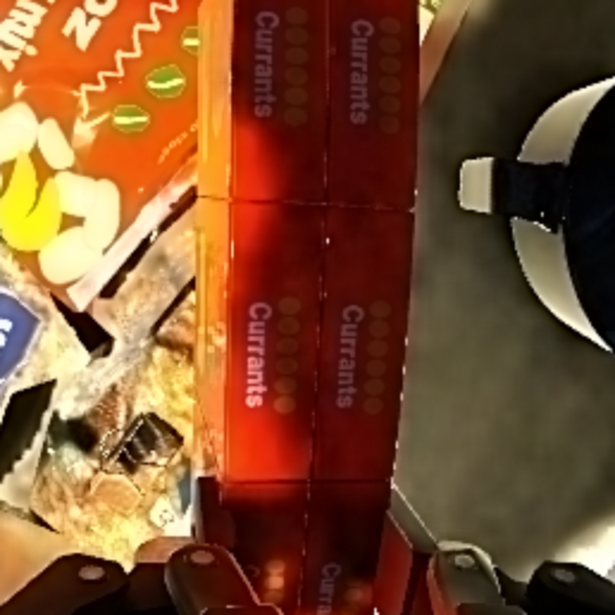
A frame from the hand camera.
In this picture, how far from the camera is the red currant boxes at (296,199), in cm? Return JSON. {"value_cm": 13.7}
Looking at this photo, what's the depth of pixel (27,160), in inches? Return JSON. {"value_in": 13.8}
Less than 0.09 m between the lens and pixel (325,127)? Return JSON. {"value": false}
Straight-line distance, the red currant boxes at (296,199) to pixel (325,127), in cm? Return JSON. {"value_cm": 1.4}
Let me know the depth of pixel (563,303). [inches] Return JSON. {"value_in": 10.1}
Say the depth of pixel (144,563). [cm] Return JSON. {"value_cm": 12.4}
